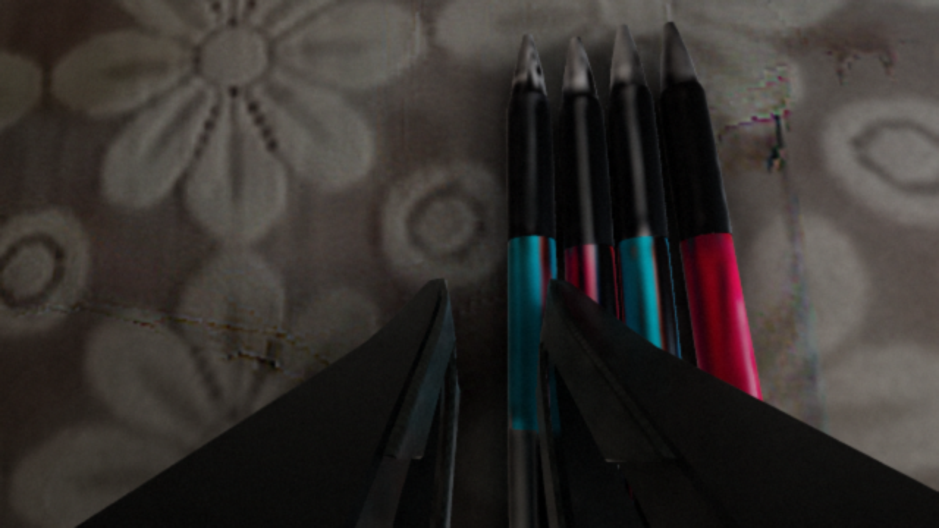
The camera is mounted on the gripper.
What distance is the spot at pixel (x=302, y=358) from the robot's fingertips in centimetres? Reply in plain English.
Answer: The spot at pixel (x=302, y=358) is located 4.6 centimetres from the end effector's fingertips.
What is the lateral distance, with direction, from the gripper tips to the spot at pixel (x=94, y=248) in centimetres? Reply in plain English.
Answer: With respect to the gripper tips, the lateral displacement of the spot at pixel (x=94, y=248) is 9.3 centimetres left.
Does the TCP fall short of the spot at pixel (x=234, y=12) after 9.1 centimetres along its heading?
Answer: No
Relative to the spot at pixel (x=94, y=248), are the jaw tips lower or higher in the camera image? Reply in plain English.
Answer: In the camera image, the jaw tips appear lower than the spot at pixel (x=94, y=248).
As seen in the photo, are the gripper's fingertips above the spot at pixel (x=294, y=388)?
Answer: Yes.
